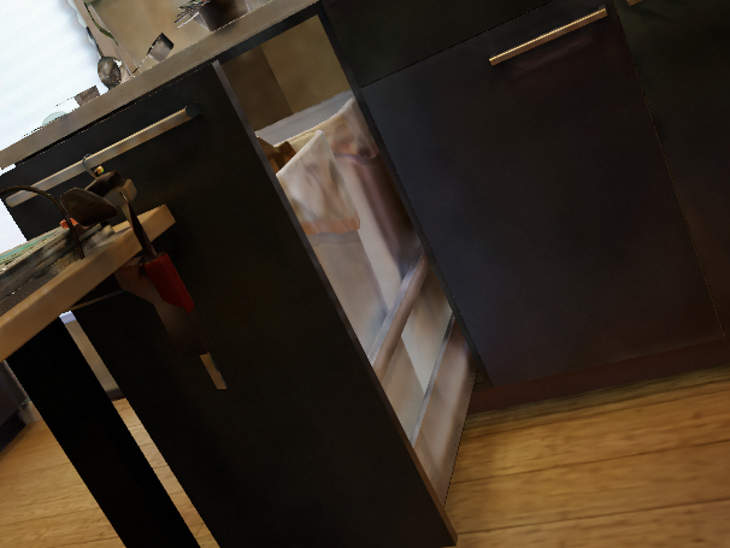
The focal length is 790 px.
- Distance (the cabinet door seen at column 537, row 99, the container seen at column 239, row 7): 51 cm
- real length of the cabinet door seen at column 537, row 99: 62 cm
- the cabinet door seen at column 537, row 99_width: 39 cm
- the container seen at column 239, row 7 depth value: 132 cm
